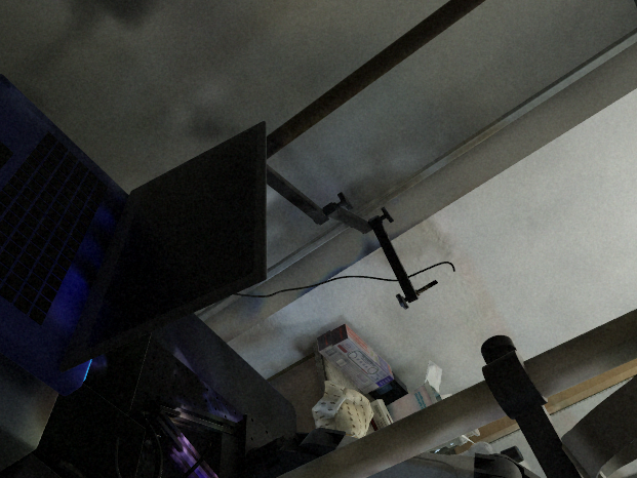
Range to the product packaging box at [345, 356]? Use a full sentence. In this image, the depth of the product packaging box at [345, 356] is roughly 1.461 m.
How much deeper does the surface at [213, 31] sit in the image than the laptop at [58, 236]? Use a full sentence. The surface at [213, 31] sits deeper in the scene than the laptop at [58, 236], by 0.512 m.
distance camera the surface at [30, 4]
Use a full sentence. The z-distance from the camera to the surface at [30, 4] is 1.103 m.
For this image, is the camera closer to the surface at [32, 10] or not, when compared with the surface at [520, 135]? Yep.
Pick the nearer of the surface at [196, 415] and the surface at [515, 322]. Use a full sentence. Checking the surface at [196, 415] against the surface at [515, 322], the one with less depth is the surface at [196, 415].
